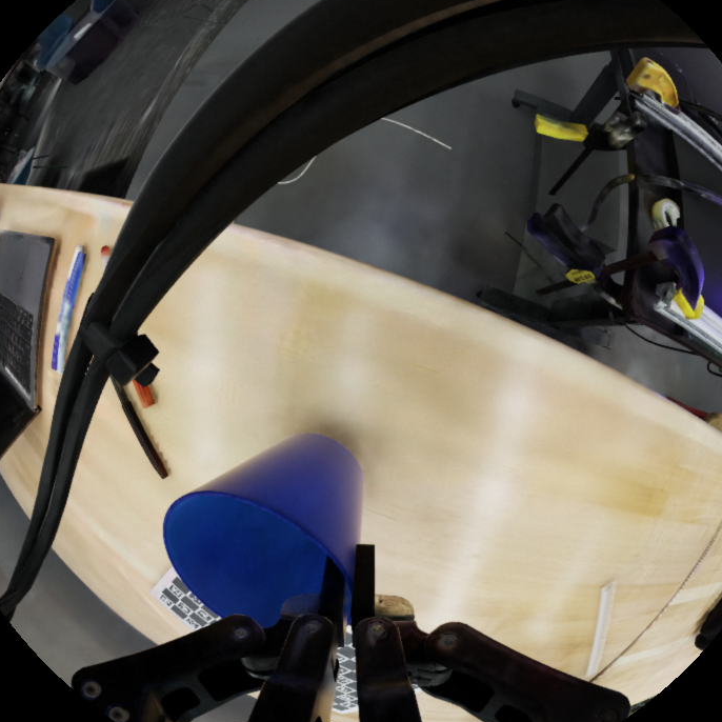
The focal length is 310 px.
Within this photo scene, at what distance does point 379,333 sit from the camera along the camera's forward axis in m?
0.187

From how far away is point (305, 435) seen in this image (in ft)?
0.569

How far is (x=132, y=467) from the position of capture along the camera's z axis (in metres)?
0.227

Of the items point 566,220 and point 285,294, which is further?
point 566,220

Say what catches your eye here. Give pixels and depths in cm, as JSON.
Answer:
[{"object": "laptop", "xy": [20, 382], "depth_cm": 23.9}, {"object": "clear plastic strip", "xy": [606, 601], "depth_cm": 17.0}]

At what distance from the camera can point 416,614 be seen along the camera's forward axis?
7.94 inches

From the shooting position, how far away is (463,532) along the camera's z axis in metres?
0.190

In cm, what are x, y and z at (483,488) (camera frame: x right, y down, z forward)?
(8.1, 8.6, 18.6)

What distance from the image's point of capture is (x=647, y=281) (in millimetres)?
207

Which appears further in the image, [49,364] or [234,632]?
[49,364]

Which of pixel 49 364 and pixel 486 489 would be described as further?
pixel 49 364

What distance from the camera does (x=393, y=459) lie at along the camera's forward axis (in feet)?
0.631

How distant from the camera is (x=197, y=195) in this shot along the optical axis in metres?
0.024

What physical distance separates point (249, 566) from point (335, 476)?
7.4 centimetres

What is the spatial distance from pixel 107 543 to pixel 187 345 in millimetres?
308

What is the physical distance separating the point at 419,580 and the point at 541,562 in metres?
0.100

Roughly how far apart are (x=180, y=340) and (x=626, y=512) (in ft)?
1.260

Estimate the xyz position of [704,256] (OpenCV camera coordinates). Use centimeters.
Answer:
(36.4, -10.5, 17.0)
